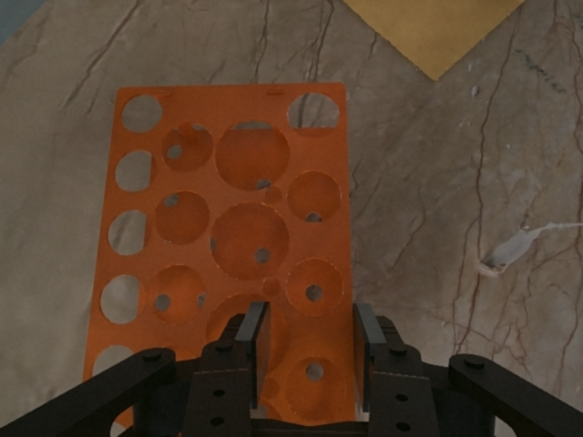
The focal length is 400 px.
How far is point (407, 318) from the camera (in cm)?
24.1
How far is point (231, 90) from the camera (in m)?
0.169
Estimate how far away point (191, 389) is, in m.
0.082
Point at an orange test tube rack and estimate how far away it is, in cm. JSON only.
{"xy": [243, 159], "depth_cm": 20.6}
